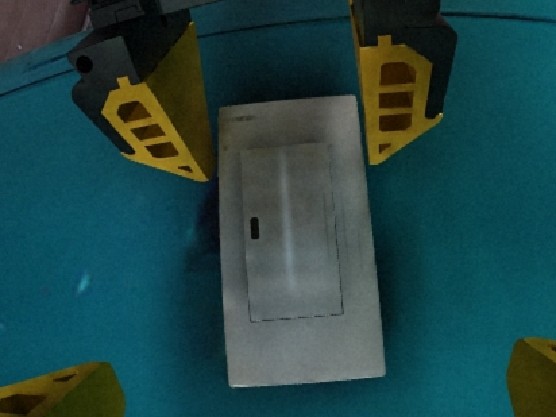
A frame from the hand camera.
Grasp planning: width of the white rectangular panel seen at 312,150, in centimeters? 5.9 centimeters
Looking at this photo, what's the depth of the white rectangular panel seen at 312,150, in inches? 6.4 inches
